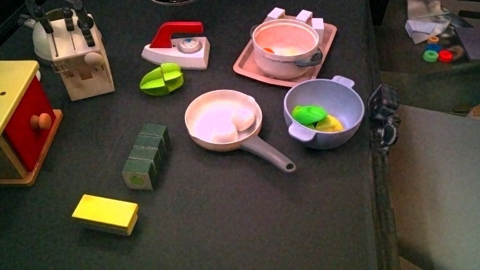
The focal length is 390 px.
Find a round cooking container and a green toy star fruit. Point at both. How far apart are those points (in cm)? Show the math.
Round cooking container: pixel (296, 64), depth ≈ 66.5 cm
Green toy star fruit: pixel (164, 82), depth ≈ 66.4 cm
Offset across the image ≈ 22.6 cm
Depth offset = 66.5 − 66.4 = 0.1 cm
Total distance = √(offset across the image² + depth offset²) = √(22.6² + 0.1²) = 22.6 cm
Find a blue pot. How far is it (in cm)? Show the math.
Location: (337, 89)
Edges: (285, 119), (364, 107)
Apparent span = √((364 − 285)² + (119 − 107)²) = 80 px
Real span ≈ 11.9 cm
Depth = focal length × real span / apparent span = 390 × 11.9 / 80 = 58.0 cm
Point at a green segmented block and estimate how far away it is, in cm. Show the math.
Location: (135, 150)
Edges: (132, 148), (161, 166)
Apparent span = √((161 − 132)² + (166 − 148)²) = 34 px
Real span ≈ 5.0 cm
Depth = focal length × real span / apparent span = 390 × 5.0 / 34 = 57.4 cm
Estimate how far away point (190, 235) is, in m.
0.499
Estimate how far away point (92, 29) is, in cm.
60.3
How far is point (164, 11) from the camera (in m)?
0.875
